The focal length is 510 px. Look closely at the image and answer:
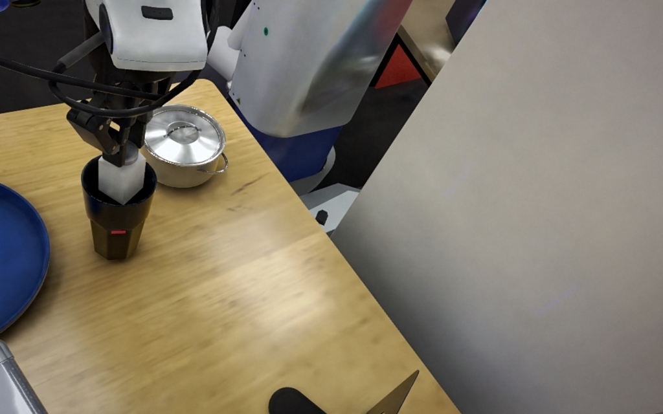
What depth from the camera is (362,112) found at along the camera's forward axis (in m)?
2.40

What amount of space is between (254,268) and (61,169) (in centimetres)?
29.4

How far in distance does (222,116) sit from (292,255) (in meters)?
0.29

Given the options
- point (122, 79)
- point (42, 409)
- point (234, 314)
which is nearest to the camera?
point (42, 409)

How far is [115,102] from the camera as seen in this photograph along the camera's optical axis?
1.419 ft

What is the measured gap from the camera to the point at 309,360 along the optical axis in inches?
25.43

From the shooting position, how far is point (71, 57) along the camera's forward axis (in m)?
0.35

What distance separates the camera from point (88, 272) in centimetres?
61.6

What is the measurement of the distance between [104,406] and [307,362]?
237mm

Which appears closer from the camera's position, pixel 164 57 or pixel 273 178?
pixel 164 57

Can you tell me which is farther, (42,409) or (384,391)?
(384,391)

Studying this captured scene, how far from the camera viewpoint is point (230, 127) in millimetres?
847

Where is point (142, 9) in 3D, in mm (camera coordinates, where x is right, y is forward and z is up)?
(-128, 344, 134)

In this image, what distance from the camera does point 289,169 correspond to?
143.1 centimetres

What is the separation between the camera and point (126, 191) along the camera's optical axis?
553mm

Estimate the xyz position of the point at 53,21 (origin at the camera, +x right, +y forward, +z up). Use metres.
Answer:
(-1.110, 2.023, 0.741)

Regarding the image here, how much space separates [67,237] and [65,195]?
0.219 ft
